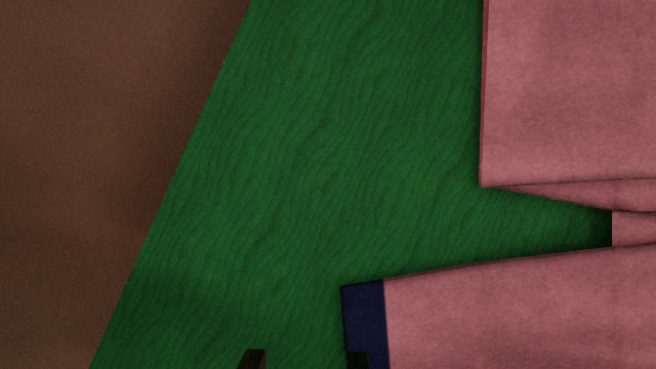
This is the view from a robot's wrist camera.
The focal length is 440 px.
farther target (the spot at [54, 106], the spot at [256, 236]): The spot at [54, 106].
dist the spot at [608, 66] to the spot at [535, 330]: 15 cm.
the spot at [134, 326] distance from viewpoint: 24 cm.
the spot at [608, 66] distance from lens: 24 cm.
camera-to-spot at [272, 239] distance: 24 cm.
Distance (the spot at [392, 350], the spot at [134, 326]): 14 cm.
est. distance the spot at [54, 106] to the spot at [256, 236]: 18 cm.
